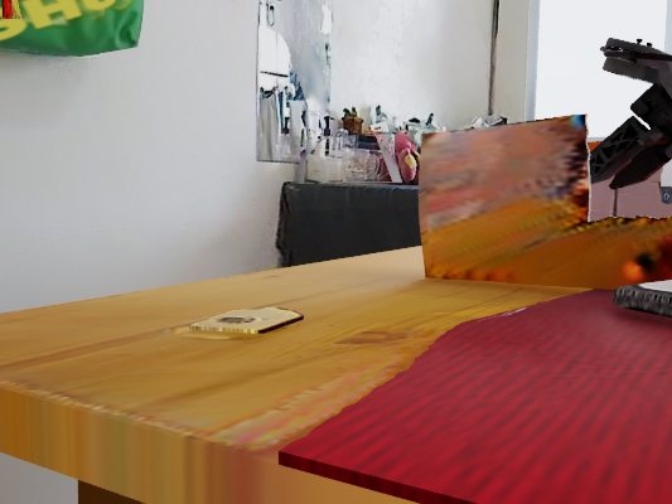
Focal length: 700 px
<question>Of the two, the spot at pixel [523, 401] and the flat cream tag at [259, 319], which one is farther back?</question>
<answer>The flat cream tag at [259, 319]</answer>
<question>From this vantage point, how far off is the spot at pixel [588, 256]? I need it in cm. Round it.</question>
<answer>About 50 centimetres</answer>
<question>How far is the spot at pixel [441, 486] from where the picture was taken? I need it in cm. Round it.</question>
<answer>About 17 centimetres</answer>
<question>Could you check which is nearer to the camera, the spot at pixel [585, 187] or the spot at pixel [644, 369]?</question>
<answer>The spot at pixel [644, 369]</answer>
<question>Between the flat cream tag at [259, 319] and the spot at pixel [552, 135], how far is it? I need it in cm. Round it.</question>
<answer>About 27 centimetres</answer>
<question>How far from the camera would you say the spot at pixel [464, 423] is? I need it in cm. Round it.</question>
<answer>About 22 centimetres</answer>
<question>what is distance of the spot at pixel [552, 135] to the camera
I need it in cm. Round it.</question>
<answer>About 50 centimetres</answer>
